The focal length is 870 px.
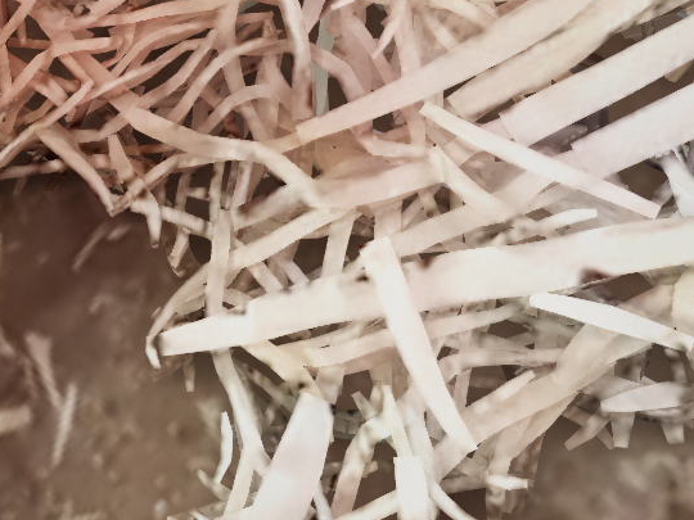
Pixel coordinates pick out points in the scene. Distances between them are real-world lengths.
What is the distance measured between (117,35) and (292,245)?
0.114 m

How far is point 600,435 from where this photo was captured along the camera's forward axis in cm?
26.5

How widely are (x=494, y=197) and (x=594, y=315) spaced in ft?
0.159

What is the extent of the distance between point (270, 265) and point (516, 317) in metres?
0.082

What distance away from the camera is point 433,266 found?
277mm

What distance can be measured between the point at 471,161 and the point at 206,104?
4.04 inches

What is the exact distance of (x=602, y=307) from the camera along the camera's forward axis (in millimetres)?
265

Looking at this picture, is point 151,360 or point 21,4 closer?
point 151,360

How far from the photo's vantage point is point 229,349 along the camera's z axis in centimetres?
28.4

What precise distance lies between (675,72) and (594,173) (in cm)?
5.4

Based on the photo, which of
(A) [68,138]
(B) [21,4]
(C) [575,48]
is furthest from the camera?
(B) [21,4]

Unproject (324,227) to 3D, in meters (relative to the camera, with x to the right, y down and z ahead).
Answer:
(-0.008, -0.011, 0.289)

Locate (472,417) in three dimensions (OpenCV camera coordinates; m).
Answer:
(0.037, 0.047, 0.264)

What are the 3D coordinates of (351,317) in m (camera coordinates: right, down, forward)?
(0.001, 0.018, 0.274)

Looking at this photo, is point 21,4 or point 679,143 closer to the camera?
point 679,143

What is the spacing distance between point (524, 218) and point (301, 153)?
0.259 ft

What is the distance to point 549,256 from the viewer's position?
10.64 inches

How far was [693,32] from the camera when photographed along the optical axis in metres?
0.286

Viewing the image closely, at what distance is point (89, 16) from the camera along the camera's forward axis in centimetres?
32.8

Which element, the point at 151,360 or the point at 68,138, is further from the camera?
the point at 68,138

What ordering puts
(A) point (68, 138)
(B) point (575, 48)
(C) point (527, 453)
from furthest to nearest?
(A) point (68, 138) > (B) point (575, 48) > (C) point (527, 453)

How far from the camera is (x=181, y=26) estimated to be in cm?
31.8

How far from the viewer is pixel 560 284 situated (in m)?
0.268
